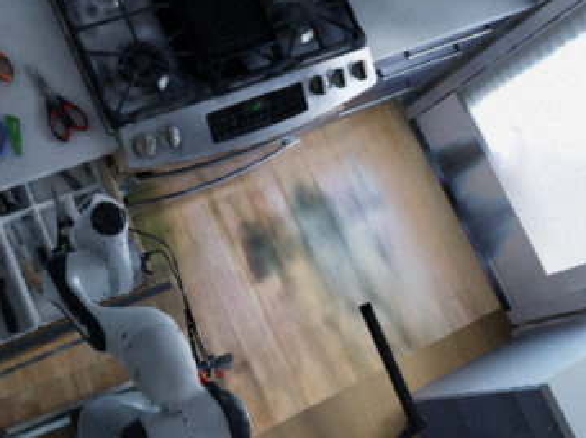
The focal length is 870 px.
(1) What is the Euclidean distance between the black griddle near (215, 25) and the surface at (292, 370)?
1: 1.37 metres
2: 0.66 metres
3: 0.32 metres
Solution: 1
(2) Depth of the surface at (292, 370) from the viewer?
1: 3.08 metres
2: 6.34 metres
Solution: 1
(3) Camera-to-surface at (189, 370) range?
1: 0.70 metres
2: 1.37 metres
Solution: 2
